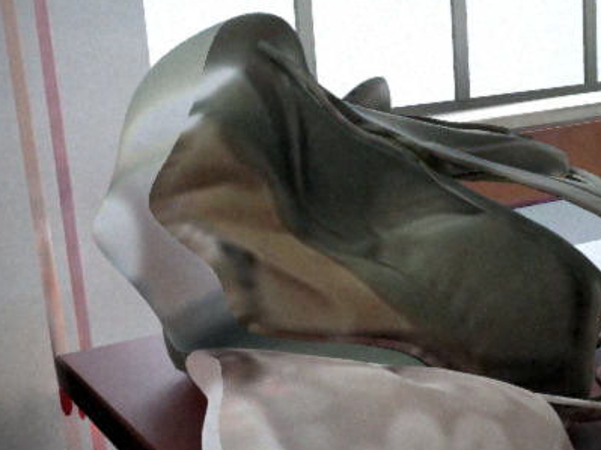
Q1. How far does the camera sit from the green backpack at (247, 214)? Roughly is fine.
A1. 20 in

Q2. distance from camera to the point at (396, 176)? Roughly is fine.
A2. 23 in

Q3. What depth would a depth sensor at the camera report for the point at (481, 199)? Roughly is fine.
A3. 24 in

